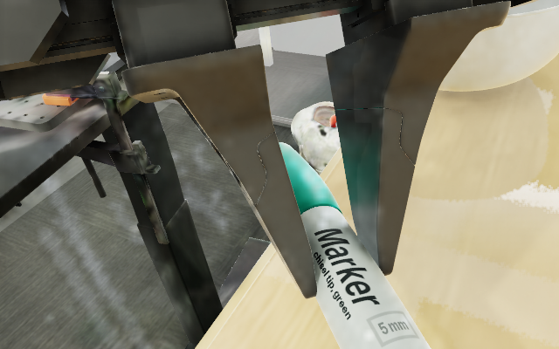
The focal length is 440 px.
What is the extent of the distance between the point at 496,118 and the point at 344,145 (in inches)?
7.83

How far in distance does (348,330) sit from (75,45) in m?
0.097

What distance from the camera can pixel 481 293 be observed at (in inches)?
7.67

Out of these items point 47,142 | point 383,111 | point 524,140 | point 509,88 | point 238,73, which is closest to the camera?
point 238,73

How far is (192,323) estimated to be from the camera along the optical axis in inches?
37.88

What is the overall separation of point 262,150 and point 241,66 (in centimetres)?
2.4

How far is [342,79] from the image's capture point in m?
0.141

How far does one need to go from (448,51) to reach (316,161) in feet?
4.357

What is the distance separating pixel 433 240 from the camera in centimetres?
22.1

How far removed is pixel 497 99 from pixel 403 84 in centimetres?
24.0

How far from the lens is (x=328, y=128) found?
4.778ft

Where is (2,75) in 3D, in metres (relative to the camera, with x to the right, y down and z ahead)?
(-0.081, -0.029, 0.130)

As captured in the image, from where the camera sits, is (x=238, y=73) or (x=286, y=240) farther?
(x=286, y=240)

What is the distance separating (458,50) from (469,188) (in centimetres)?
15.6

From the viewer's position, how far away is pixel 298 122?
1566mm

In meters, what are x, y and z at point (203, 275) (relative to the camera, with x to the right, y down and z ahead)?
(-0.159, 0.212, 0.936)

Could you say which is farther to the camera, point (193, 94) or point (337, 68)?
point (337, 68)

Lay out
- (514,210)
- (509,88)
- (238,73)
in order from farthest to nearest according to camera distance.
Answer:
(509,88), (514,210), (238,73)

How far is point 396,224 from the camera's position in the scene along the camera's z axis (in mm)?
127

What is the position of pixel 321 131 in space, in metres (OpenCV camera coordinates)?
(0.139, -0.142, 1.460)

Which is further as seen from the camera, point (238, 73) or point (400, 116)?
point (400, 116)

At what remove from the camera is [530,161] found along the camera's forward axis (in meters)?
0.260

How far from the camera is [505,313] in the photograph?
186 mm
